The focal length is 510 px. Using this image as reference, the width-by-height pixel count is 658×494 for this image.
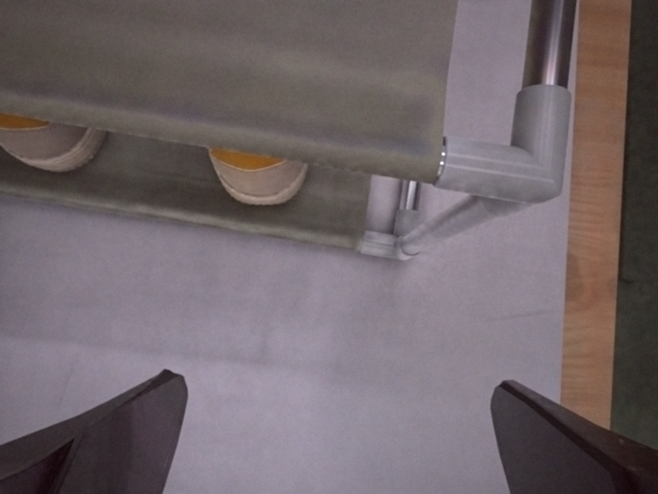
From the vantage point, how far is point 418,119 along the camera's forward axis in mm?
133

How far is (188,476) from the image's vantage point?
30.3cm

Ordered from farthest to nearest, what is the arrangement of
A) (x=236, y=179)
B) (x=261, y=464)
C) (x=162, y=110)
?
(x=261, y=464) → (x=236, y=179) → (x=162, y=110)

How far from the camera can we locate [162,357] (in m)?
0.310

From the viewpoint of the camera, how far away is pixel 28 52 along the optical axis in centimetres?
13.0

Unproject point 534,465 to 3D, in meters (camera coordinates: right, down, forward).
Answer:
(0.046, 0.048, 0.112)

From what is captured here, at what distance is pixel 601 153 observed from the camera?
0.360 meters

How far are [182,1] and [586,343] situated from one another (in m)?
0.326

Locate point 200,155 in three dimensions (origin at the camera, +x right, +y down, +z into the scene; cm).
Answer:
(-8.2, -5.9, 32.4)

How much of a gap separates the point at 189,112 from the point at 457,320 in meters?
0.240

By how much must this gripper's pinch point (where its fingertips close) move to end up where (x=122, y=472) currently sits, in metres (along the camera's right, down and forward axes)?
(-0.044, 0.012, -0.034)

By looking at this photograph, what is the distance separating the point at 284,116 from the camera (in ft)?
0.426

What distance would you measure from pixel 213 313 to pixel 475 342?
6.54 inches

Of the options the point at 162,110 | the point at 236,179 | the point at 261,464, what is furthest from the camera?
the point at 261,464

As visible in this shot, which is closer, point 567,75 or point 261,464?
point 567,75

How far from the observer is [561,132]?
0.433 ft

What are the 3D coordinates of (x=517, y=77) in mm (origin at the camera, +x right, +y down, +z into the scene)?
(127, -114, 342)

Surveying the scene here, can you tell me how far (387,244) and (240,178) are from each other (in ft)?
0.320

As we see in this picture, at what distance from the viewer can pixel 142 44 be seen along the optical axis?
134mm

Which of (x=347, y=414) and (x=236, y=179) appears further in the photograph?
(x=347, y=414)

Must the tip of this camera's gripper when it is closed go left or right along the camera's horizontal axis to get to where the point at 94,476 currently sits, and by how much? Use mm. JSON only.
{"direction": "left", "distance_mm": 45}

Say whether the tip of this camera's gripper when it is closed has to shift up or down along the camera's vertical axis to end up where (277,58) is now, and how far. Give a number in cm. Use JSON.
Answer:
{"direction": "up", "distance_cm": 8.5}

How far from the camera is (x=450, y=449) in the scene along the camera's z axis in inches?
12.28

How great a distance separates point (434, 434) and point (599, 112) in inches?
9.98

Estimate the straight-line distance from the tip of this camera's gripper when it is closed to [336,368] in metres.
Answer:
0.181

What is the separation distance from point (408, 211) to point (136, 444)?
232mm
